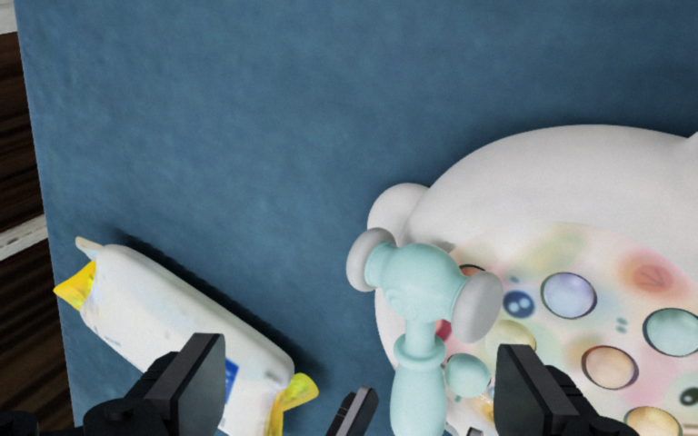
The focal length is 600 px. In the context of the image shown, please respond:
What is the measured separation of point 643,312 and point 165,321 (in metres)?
0.323

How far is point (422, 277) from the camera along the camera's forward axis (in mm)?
269

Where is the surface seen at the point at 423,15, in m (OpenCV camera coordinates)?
(0.038, -0.102, 0.302)

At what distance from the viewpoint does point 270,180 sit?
1.310 ft

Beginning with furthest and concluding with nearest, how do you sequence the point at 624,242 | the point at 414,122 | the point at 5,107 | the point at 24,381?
the point at 24,381, the point at 5,107, the point at 414,122, the point at 624,242

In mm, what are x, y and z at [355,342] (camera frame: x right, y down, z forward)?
(5, 89, 425)

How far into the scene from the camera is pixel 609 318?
10.56 inches

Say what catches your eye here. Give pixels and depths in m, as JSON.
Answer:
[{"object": "green toy hammer", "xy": [433, 287], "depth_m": 0.268}]

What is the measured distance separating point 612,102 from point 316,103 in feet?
0.531

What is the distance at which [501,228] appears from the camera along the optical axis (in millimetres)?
275

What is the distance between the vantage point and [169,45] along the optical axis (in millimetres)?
392

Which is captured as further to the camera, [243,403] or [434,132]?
[243,403]

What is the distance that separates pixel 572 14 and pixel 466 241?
113 millimetres

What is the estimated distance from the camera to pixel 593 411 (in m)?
0.120

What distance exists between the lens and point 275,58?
1.169ft

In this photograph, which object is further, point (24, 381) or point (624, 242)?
point (24, 381)

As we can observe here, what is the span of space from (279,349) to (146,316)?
0.335ft

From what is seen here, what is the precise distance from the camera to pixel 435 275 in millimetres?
269
